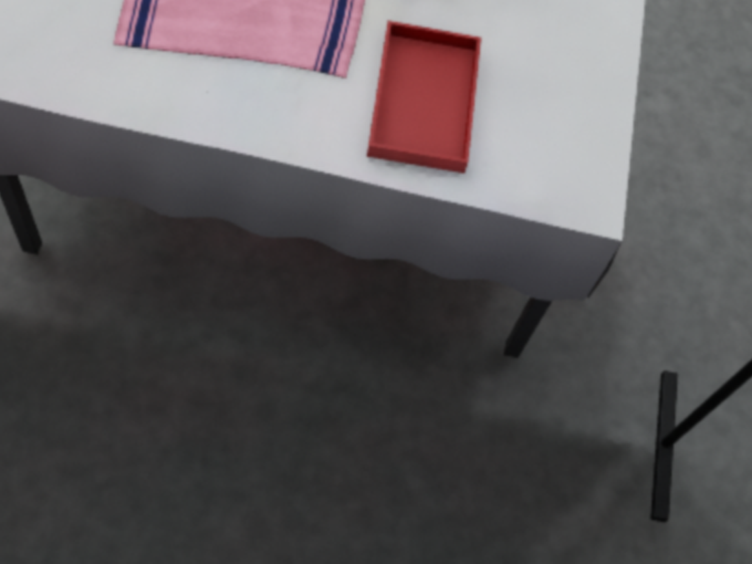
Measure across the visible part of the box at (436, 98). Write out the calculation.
Physical span ≈ 19.6 cm
Opposite edges: (378, 89), (474, 104)
Span in pixels = sqrt((474 - 378)^2 + (104 - 89)^2) = 97 px
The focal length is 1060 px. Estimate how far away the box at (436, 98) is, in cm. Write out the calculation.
Depth = focal length * physical span / span in pixels = 1060 * 19.6 / 97 = 214.2 cm
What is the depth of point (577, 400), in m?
2.731
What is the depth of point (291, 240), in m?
2.816
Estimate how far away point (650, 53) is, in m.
3.246
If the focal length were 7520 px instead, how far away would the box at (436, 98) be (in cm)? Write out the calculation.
Depth = focal length * physical span / span in pixels = 7520 * 19.6 / 97 = 1519.5 cm
